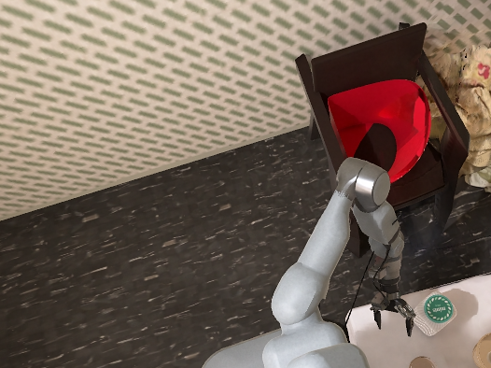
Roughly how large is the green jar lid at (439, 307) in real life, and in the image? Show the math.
Physical size ≈ 9.2 cm
Endpoints: (428, 319), (448, 298)
Apparent size = √((448 − 428)² + (319 − 298)²) = 29 px
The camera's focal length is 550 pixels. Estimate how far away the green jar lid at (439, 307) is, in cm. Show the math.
Distance from the camera = focal length × physical size / apparent size = 550 × 9.2 / 29 = 174.5 cm
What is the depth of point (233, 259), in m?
2.54
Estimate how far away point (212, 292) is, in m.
2.49
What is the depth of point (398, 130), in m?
2.18
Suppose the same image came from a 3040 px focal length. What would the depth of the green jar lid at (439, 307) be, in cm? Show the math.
Distance from the camera = focal length × physical size / apparent size = 3040 × 9.2 / 29 = 964.4 cm
